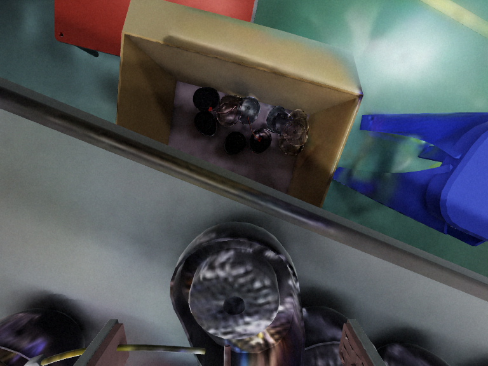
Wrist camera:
What is the Euclidean distance from the gripper fingertips to the point at (x=474, y=359)?
My estimate: 215 millimetres.

how far r the fingers from the point at (x=277, y=274)
I estimate 35 millimetres.

Distance and direction, both horizontal and vertical, from the gripper's aim to the point at (x=390, y=351)?
Jog 111 millimetres right and 63 millimetres down.

gripper pushed 20 millimetres where it points... still short of the point at (x=390, y=351)?
Yes.

